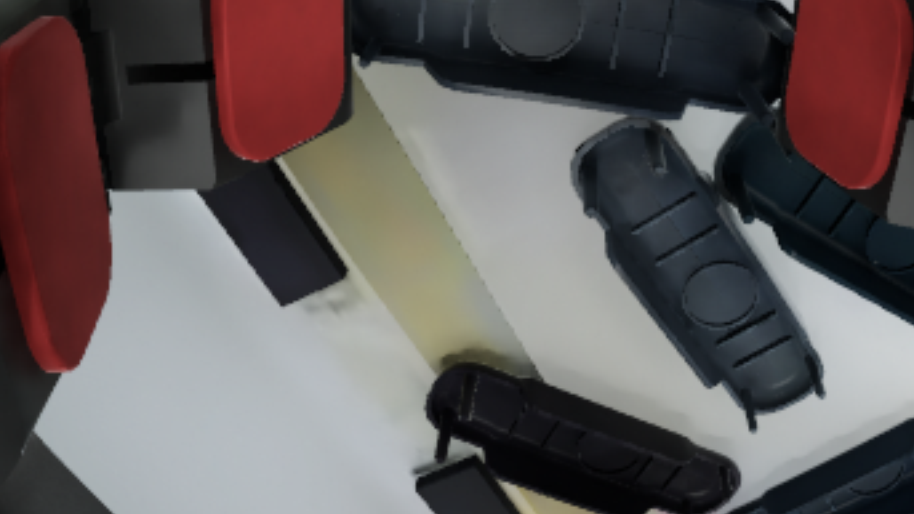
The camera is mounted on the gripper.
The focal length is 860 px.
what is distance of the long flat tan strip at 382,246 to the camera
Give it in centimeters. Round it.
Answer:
The depth is 20 centimeters.
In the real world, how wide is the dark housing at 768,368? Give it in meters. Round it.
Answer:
My estimate is 0.03 meters.
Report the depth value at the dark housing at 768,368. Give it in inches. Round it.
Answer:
The camera is 8 inches from the dark housing at 768,368.
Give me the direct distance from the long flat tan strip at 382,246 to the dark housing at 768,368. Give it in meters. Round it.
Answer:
Around 0.10 meters.
